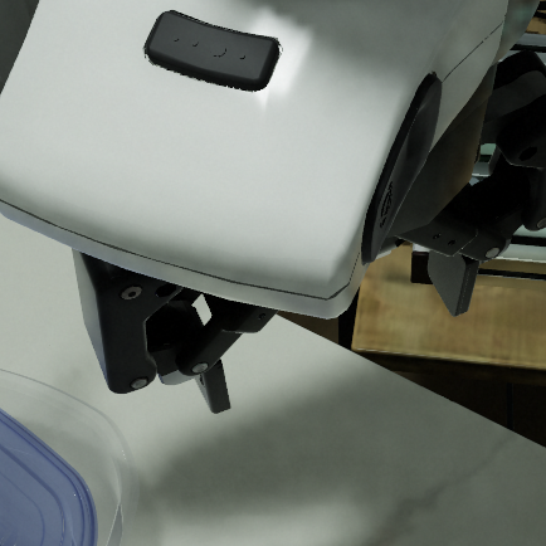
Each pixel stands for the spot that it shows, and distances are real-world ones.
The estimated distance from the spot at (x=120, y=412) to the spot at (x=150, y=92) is 0.371 meters.
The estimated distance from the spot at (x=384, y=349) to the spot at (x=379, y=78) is 0.603 meters.
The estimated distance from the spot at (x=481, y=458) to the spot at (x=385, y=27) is 0.357 meters.
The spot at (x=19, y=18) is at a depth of 1.167 meters.
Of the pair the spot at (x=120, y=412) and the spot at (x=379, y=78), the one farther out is the spot at (x=120, y=412).
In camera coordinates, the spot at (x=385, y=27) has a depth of 0.161 meters.
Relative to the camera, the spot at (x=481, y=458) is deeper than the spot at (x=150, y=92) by 0.322 meters.
